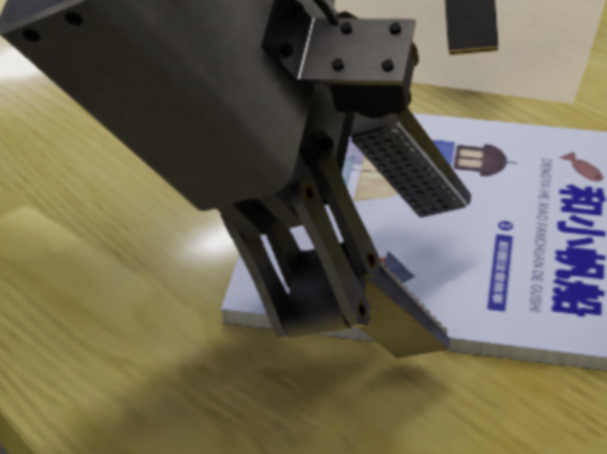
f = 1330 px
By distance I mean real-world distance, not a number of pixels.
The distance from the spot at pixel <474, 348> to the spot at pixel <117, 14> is 0.219m.
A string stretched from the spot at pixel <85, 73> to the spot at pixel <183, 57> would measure 0.029m.
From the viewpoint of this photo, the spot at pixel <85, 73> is 0.384m away.
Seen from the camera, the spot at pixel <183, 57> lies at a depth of 0.381m.
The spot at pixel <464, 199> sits 0.532m from the camera.
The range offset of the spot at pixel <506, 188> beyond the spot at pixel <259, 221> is 0.142m.
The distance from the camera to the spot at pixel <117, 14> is 0.364m.
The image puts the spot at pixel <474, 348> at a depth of 0.516m.
